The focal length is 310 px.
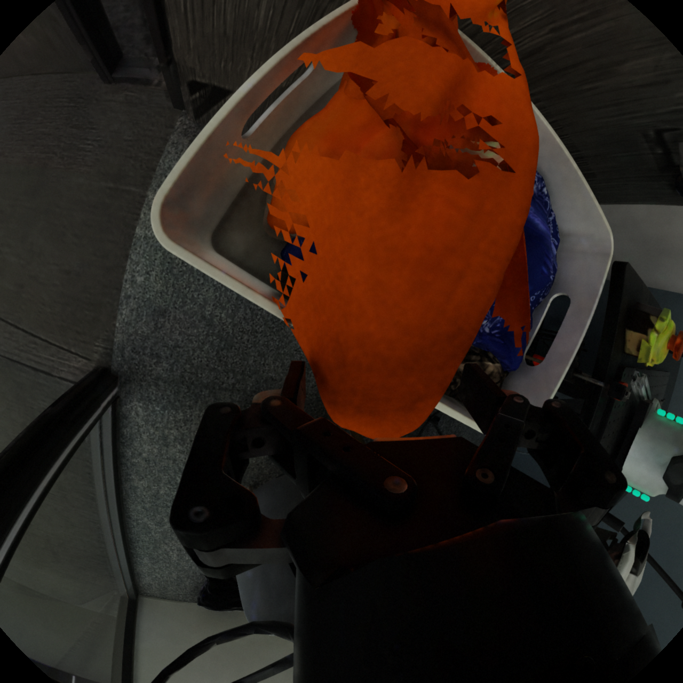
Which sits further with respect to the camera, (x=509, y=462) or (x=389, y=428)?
(x=389, y=428)

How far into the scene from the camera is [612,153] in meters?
0.302

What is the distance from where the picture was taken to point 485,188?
97 millimetres

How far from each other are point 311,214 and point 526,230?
0.941ft

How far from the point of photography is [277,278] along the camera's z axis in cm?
30.6

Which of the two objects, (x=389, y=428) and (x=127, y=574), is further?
(x=127, y=574)

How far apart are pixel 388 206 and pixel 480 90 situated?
0.211 ft

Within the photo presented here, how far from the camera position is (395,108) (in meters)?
0.119

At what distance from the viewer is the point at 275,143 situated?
266 mm

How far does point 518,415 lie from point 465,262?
0.209 ft

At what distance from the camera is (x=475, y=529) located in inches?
2.44

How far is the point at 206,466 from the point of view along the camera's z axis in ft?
0.254

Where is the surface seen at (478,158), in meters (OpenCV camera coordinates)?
(0.094, -0.125, 0.170)

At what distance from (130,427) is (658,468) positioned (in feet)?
4.667

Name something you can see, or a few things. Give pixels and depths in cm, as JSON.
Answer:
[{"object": "yellow block", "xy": [644, 330], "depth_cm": 28.0}]

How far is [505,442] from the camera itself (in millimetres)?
85

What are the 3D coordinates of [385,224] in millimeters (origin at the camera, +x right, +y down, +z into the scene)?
(16, -43, 106)
